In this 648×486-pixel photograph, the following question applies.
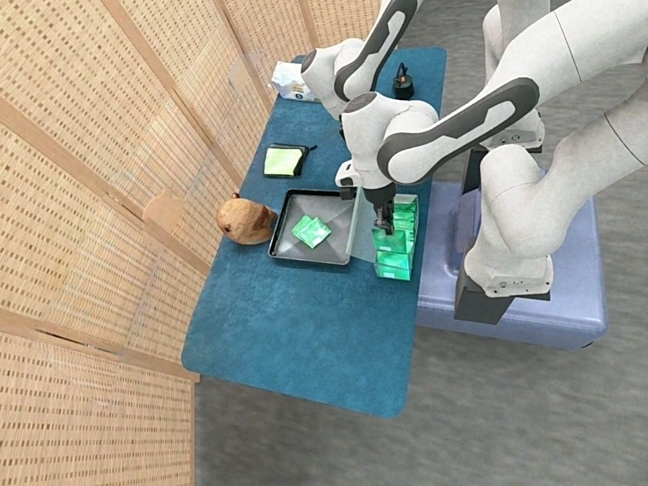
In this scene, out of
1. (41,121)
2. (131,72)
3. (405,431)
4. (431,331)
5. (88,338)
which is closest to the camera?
(41,121)

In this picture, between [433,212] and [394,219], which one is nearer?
[394,219]

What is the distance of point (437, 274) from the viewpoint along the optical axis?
1.402 meters

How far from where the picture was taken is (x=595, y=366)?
148.5cm

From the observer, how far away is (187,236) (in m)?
1.739

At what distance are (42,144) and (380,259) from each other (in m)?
1.055

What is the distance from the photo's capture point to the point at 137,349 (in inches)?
56.58

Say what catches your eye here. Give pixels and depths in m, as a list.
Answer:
- green tea sachet [398,243]: 0.926 m
- black kettle [409,92]: 1.386 m
- brown capybara plush [255,230]: 1.194 m

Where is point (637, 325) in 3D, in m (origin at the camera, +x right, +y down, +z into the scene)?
(1.309, 0.345, 1.519)

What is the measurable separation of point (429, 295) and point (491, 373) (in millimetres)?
514

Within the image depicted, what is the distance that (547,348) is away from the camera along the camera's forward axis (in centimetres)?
155.3

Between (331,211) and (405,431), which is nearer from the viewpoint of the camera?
(331,211)

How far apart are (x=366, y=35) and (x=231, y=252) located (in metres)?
1.736

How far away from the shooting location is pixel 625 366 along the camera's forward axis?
146.2cm

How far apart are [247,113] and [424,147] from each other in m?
1.637

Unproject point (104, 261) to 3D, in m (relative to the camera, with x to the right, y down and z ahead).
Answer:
(-0.779, 0.066, 1.289)

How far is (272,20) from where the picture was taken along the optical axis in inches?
76.32

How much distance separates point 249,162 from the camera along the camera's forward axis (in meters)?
2.115
